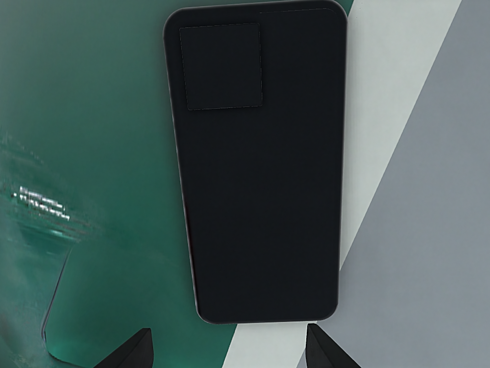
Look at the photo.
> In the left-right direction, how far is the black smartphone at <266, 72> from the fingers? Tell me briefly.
My estimate is 0.6 in to the right.
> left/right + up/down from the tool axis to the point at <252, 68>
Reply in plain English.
0.4 in to the right and 3.7 in up, then it's aligned.
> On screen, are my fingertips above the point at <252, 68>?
No.
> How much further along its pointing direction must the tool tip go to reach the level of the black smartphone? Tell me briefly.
About 2.2 in along the axis.
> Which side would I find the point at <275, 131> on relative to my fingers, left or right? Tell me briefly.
I'd say right.
